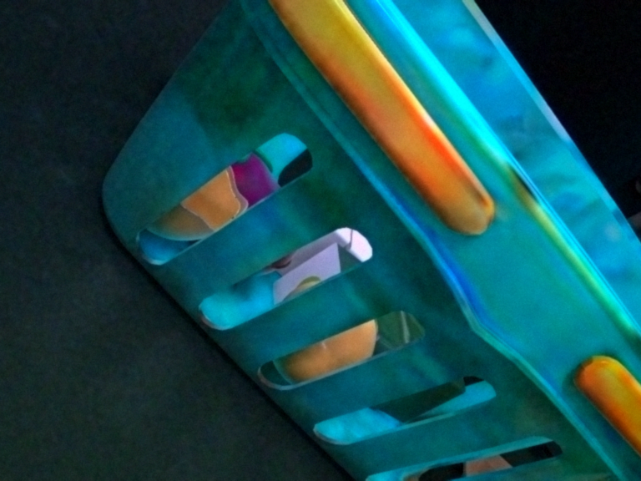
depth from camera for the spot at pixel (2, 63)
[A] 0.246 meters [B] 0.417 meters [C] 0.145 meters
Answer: [A] 0.246 meters
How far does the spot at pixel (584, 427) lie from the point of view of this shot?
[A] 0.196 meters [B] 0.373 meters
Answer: [A] 0.196 meters
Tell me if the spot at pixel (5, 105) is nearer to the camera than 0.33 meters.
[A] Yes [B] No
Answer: [A] Yes
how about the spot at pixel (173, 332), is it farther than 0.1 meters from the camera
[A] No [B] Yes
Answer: [B] Yes
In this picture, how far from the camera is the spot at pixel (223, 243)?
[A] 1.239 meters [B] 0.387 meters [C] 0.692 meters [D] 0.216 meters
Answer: [D] 0.216 meters
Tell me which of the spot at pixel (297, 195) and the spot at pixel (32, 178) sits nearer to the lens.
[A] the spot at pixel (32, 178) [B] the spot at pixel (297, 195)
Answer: [B] the spot at pixel (297, 195)
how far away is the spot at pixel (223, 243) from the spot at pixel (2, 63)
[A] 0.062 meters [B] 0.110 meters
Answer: [B] 0.110 meters
